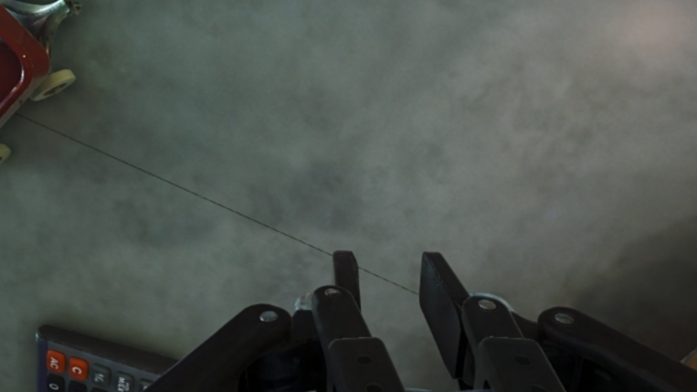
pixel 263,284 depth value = 246 mm
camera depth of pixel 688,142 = 205 mm
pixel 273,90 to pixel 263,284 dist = 105 mm
